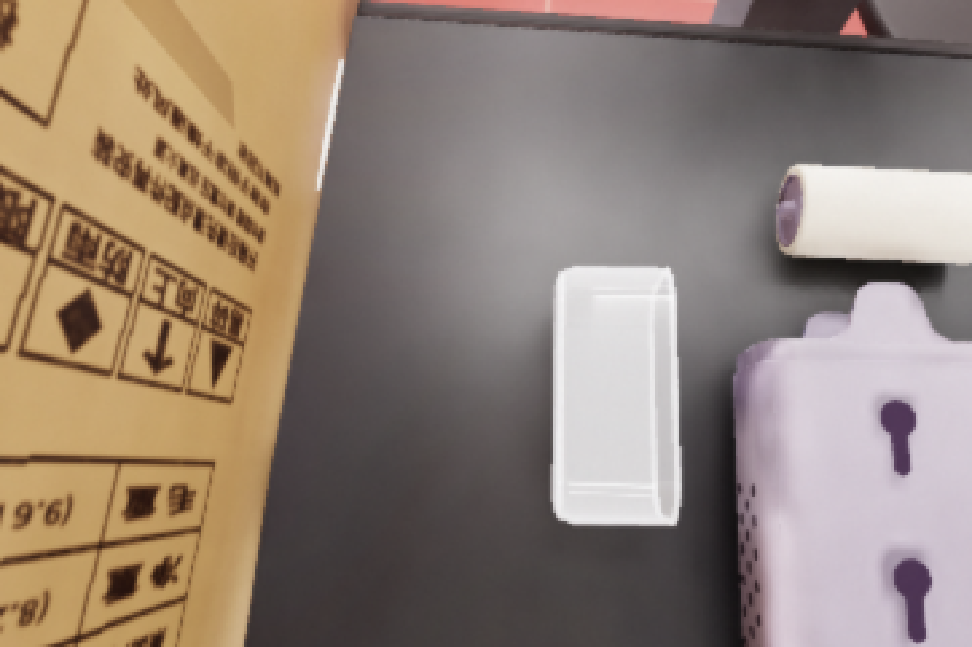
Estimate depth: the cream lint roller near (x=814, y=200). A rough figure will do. 21 centimeters
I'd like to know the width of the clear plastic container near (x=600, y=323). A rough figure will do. 3 centimeters
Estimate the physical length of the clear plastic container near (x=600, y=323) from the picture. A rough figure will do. 7 centimeters
